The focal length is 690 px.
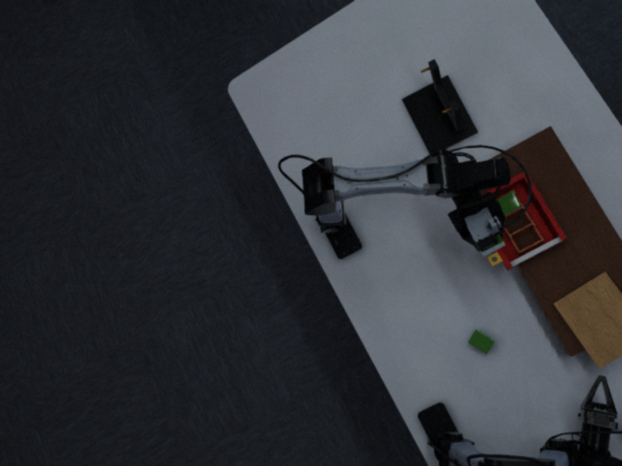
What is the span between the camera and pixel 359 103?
1813mm

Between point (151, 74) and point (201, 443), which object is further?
point (151, 74)

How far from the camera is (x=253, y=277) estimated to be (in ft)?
8.573

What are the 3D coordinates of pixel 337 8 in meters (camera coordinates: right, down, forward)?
(0.102, -0.870, 2.665)

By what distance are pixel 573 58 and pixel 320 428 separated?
59.35 inches

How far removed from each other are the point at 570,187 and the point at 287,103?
75.9 cm

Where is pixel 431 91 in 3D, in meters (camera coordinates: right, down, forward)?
(0.307, -0.361, 1.759)

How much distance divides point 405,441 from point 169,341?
966 millimetres

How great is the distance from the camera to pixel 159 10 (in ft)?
9.403

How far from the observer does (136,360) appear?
2694 mm

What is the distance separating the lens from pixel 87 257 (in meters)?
2.807

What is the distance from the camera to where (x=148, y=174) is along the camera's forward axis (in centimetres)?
278.3

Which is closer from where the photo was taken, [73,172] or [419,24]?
[419,24]

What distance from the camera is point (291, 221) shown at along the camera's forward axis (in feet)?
8.541

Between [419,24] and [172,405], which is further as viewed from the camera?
[172,405]

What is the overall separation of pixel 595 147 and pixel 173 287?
165.8 cm

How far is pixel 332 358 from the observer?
2497 millimetres
